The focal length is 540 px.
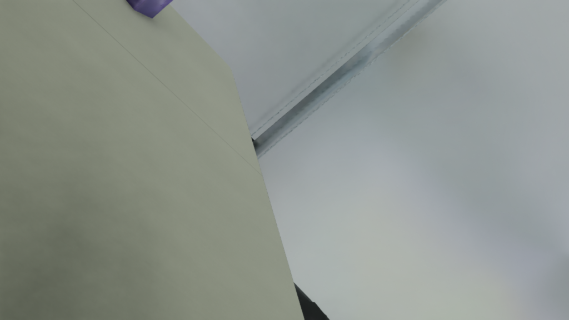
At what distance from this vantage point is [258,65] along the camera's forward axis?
121.1cm

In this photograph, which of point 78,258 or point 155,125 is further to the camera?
point 155,125

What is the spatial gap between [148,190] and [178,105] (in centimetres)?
20.0

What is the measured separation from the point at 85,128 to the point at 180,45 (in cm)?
42.1

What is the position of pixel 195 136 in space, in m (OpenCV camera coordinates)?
(-0.084, -0.022, 0.514)

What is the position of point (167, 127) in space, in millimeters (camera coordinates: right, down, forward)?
(-101, -28, 467)

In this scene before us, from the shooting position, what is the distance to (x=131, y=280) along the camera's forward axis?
268 mm

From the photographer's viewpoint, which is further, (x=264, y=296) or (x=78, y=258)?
(x=264, y=296)

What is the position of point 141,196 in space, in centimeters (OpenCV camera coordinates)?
(-8.9, 2.3, 33.8)

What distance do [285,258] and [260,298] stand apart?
0.353 ft

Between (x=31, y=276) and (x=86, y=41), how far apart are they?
281 millimetres

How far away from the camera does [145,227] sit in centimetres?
31.5

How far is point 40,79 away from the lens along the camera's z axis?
0.33 m

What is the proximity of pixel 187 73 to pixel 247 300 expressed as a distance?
1.221 ft

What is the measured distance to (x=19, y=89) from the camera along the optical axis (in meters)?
0.30

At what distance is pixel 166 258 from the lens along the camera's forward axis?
1.020 feet

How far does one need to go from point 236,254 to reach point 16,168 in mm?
185

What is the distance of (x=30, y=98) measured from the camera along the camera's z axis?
12.16 inches

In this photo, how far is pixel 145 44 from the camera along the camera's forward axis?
23.40 inches

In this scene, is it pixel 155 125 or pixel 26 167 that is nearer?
pixel 26 167

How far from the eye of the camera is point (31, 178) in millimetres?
258

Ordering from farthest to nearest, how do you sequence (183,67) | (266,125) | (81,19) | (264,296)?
1. (266,125)
2. (183,67)
3. (81,19)
4. (264,296)

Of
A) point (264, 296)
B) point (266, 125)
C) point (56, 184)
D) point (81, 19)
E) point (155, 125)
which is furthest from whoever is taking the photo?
point (266, 125)
